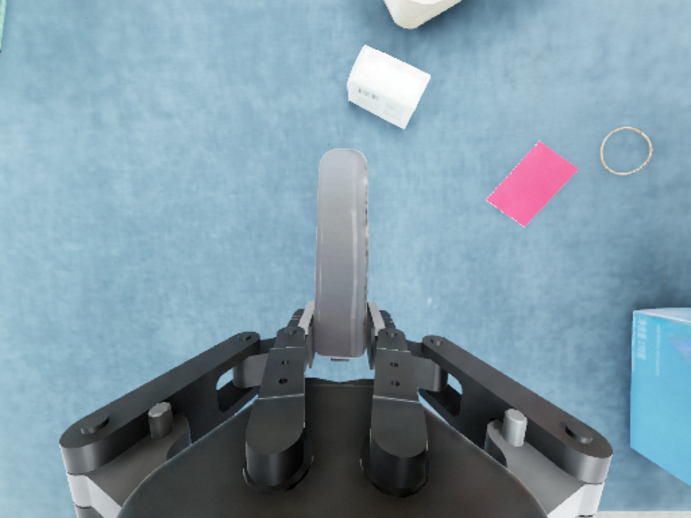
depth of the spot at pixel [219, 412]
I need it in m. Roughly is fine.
roughly 0.09 m
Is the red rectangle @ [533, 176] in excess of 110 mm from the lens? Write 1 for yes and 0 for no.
1
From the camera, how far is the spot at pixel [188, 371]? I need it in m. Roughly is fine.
roughly 0.08 m
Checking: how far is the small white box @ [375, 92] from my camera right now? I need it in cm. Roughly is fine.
roughly 20 cm
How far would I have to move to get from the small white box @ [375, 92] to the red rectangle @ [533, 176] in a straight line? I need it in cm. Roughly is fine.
roughly 17 cm
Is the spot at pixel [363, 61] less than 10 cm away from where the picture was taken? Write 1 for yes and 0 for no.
0
